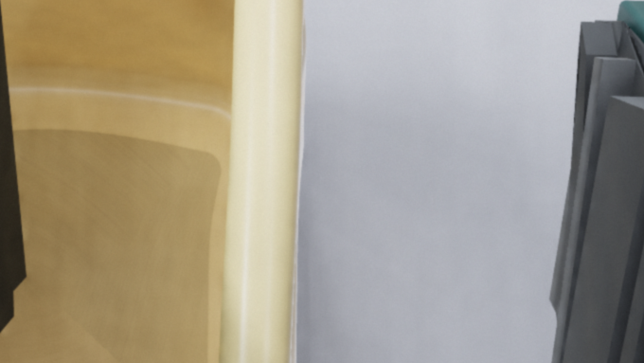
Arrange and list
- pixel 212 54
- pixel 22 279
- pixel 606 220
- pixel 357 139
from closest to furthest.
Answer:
pixel 606 220, pixel 22 279, pixel 212 54, pixel 357 139

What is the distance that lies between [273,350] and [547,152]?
126mm

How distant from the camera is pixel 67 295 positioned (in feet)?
0.58

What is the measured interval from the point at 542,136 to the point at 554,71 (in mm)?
12

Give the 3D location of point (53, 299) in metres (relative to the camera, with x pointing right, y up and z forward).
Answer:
(-0.044, -0.019, 0.176)

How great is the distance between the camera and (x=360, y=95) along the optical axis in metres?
0.19

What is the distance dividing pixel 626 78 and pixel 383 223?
12.1cm

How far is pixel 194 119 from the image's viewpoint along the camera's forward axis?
18.3 cm

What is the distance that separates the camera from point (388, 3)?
19.5cm

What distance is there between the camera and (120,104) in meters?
0.18

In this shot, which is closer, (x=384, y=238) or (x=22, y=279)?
(x=22, y=279)

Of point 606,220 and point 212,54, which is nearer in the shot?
point 606,220

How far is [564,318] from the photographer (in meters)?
0.07

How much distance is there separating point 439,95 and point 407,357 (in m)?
0.05

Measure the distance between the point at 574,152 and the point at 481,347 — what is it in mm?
112

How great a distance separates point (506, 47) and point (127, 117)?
0.224ft

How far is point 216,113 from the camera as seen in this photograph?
183 millimetres

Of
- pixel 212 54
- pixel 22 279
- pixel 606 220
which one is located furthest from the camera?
pixel 212 54

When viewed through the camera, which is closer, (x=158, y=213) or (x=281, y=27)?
(x=281, y=27)

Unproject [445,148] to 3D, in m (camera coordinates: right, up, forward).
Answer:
(0.022, 0.006, 0.189)

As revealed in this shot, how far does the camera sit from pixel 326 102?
7.52 inches

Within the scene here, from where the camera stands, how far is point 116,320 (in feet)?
0.57

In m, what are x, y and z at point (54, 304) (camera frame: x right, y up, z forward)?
(-0.044, -0.020, 0.176)
